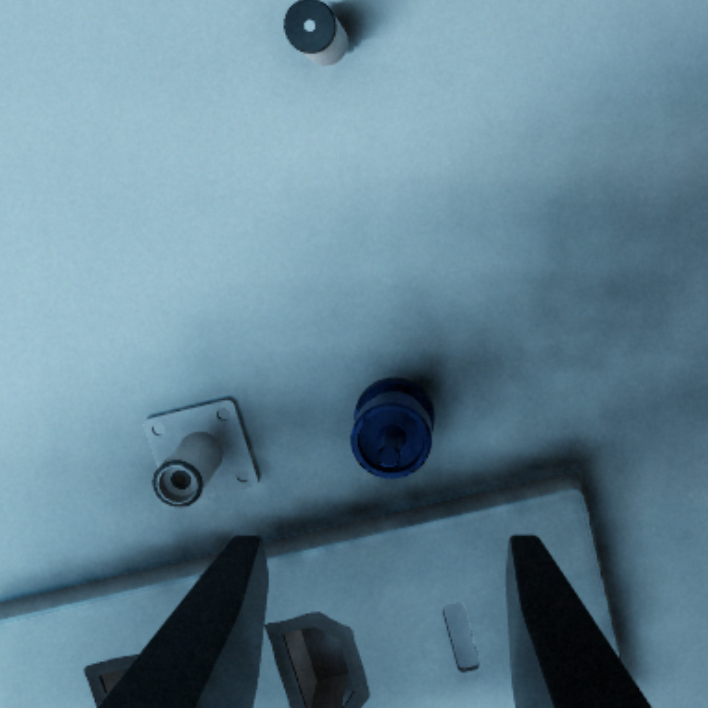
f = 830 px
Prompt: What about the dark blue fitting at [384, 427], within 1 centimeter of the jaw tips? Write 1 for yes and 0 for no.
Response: 0

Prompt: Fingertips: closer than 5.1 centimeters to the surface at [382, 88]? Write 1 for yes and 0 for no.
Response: 0

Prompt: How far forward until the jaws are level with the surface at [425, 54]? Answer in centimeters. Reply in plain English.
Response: Still 6.1 centimeters.

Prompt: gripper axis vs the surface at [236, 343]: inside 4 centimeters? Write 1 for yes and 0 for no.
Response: 1

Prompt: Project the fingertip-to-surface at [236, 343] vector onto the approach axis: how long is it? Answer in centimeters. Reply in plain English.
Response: 4.2 centimeters ahead.

